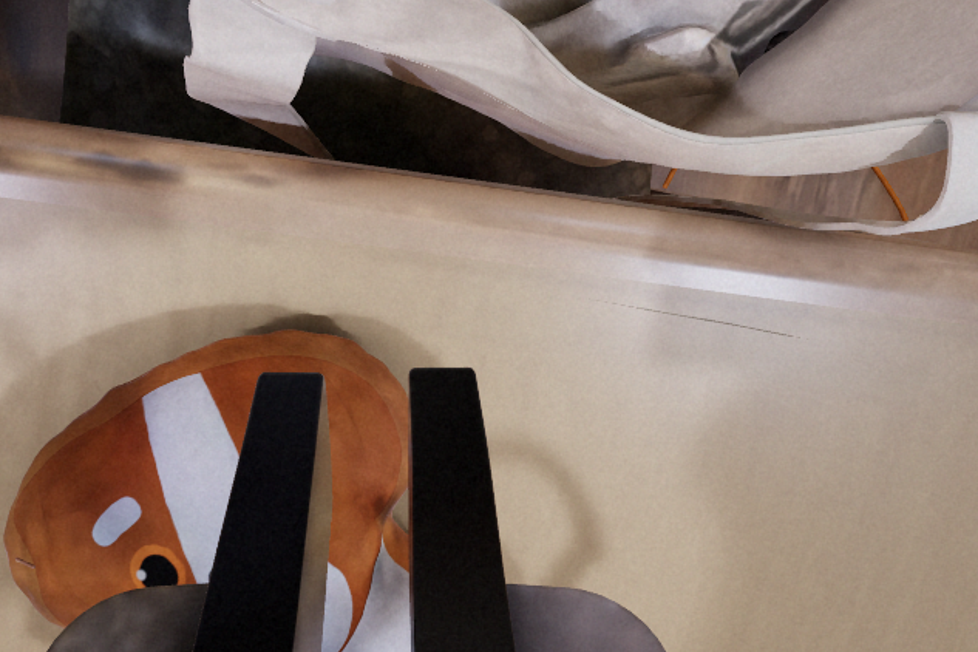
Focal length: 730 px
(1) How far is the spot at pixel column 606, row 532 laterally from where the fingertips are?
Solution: Right 70 millimeters.
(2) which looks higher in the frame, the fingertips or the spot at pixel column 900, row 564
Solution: The fingertips.
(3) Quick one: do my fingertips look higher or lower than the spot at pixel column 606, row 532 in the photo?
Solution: Higher.
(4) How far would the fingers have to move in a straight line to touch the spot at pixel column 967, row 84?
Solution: 211 millimeters.
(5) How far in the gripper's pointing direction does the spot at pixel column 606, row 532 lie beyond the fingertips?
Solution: 93 millimeters.
